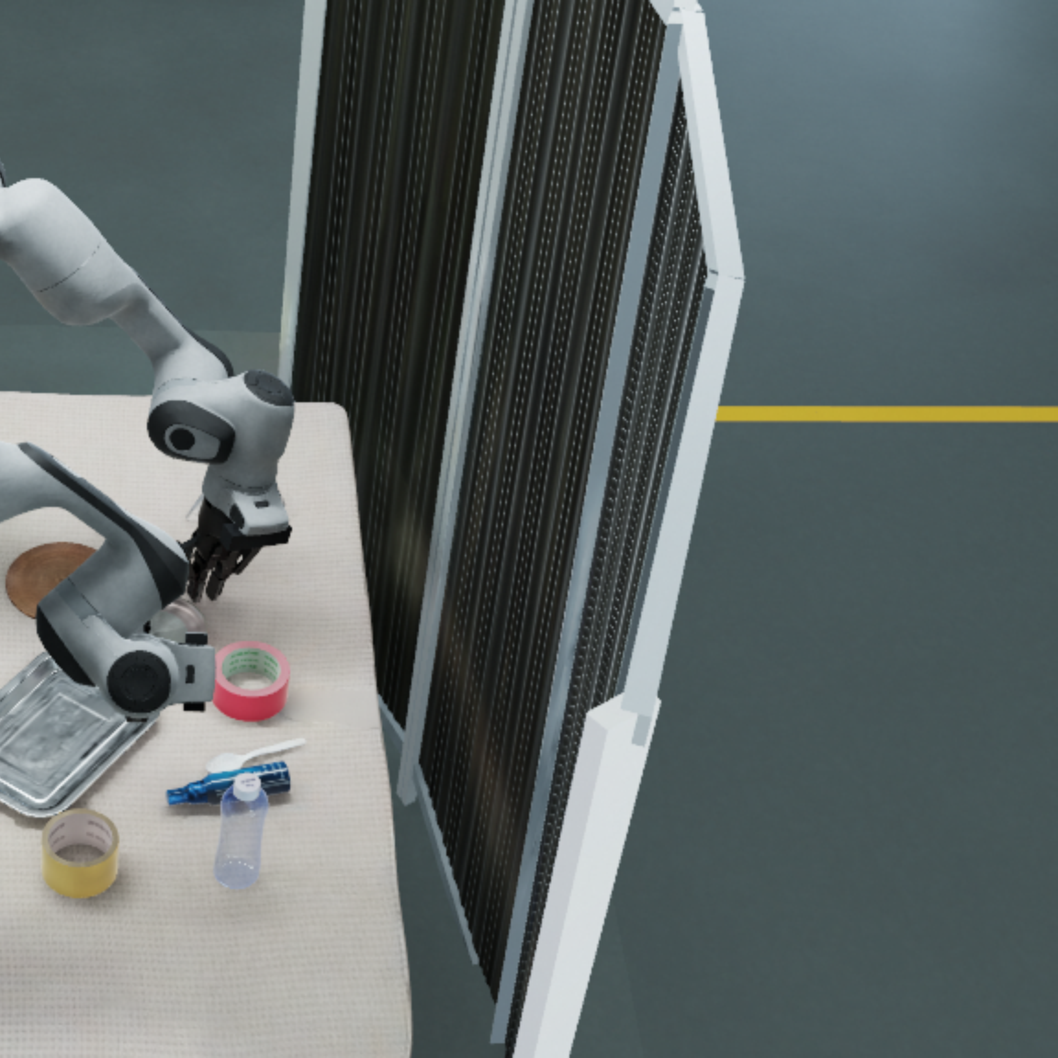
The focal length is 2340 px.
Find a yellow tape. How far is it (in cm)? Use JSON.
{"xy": [100, 827], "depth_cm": 281.1}
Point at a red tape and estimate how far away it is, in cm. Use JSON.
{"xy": [265, 665], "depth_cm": 306.7}
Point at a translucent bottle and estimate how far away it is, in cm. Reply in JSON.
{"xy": [243, 829], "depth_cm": 273.6}
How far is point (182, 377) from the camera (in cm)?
294.9
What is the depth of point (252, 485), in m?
2.969
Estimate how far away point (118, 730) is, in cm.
298.4
